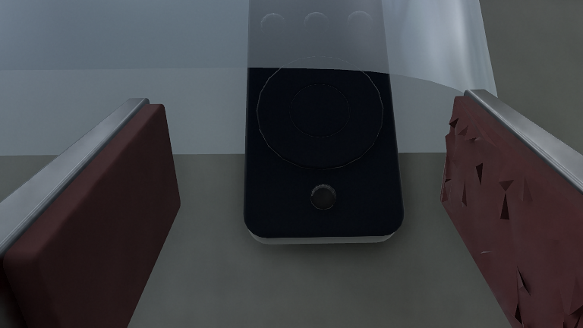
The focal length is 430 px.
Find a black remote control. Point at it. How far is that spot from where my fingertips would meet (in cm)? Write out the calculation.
Where the fingertips would meet: pixel (306, 153), depth ≈ 8.0 cm
Black remote control: pixel (344, 121), depth ≈ 10.4 cm
Ahead = object depth - fingertip depth = 10.4 - 8.0 = 2.4 cm
Right of the fingertips ≈ 1.0 cm
Down from the fingertips ≈ -0.8 cm
Straight-line distance = √(ahead² + right² + down²) = √(2.4² + 1.0² + (-0.8)²) = 2.7 cm
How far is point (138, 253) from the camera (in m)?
0.06
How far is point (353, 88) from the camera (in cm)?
10.7
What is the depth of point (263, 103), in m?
0.11
